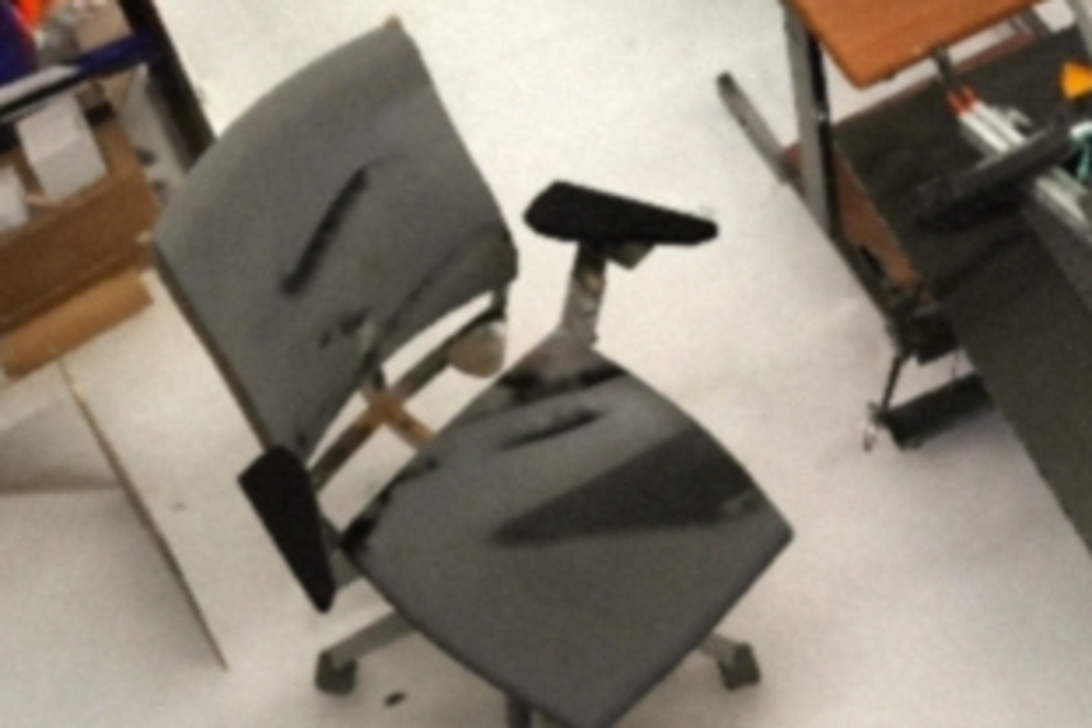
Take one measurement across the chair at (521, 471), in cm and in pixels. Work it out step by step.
Real size ~ 94.9 cm
Opposite edges: (349, 42), (620, 717)
Apparent size = sqrt((620 - 349)**2 + (717 - 42)**2) = 727 px
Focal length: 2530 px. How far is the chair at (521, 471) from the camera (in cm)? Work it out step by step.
Depth = focal length * real size / apparent size = 2530 * 94.9 / 727 = 330.3 cm
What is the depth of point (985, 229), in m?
3.35
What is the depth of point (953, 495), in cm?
393.9
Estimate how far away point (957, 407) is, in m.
3.97
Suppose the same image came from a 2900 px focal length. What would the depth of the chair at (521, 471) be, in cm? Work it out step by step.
Depth = focal length * real size / apparent size = 2900 * 94.9 / 727 = 378.6 cm
